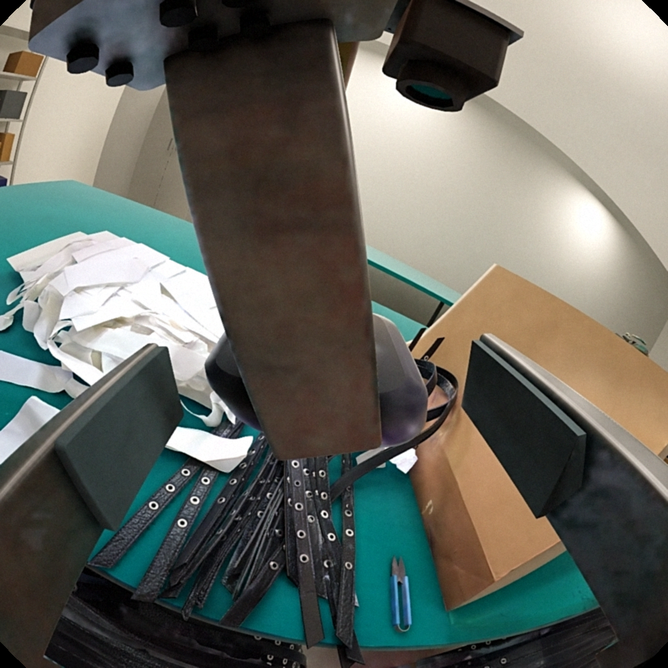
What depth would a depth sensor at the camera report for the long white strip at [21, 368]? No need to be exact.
10 inches
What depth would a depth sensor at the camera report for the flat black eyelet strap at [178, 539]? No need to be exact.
9 inches
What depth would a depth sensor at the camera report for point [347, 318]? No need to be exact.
2 inches
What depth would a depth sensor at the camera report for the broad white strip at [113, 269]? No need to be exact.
15 inches
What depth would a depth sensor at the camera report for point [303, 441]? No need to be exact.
2 inches
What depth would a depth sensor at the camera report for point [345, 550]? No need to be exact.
12 inches
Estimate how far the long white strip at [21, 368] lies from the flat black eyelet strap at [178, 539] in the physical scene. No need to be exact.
12 inches
